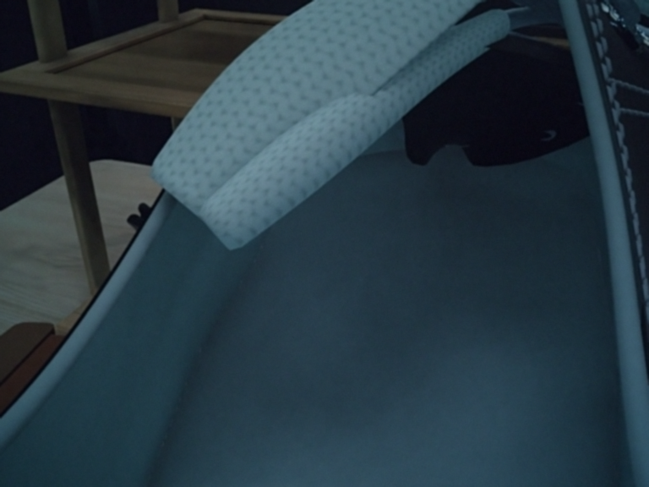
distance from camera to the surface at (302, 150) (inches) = 2.4
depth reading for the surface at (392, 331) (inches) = 4.6
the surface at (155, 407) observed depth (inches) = 3.5
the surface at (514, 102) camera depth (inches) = 5.2
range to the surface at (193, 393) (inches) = 4.0
